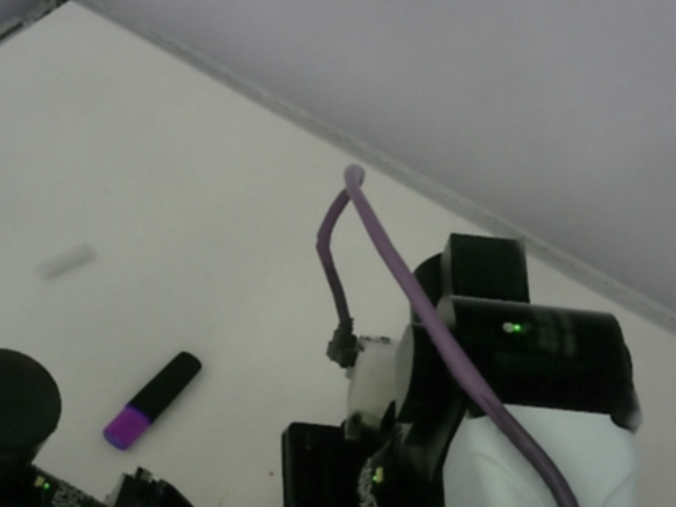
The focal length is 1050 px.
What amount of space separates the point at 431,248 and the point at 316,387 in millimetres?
207

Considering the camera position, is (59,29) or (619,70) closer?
(619,70)

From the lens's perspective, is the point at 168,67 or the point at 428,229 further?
the point at 168,67

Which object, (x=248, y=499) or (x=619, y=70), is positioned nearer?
(x=248, y=499)

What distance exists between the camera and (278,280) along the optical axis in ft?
3.248

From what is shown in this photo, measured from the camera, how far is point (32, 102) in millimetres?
1097

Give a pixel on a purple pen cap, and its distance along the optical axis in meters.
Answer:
(127, 423), 0.851 meters

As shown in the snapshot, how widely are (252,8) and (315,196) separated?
0.220 metres

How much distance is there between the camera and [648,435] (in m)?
0.935

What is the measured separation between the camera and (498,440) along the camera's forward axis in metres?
0.360

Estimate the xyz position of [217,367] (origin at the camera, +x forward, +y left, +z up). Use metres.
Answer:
(0.918, 0.106, -0.100)

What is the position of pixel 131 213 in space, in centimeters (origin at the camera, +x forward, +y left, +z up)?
(101.8, 20.2, 3.9)

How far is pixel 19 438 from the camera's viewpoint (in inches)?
19.63

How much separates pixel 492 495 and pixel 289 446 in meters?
0.218

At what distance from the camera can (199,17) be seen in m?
1.168

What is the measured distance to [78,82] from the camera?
112.7cm

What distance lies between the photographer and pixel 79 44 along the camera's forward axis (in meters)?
1.168

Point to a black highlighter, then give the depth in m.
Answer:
[173, 383], 0.883 m

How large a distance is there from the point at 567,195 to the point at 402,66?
0.681 ft
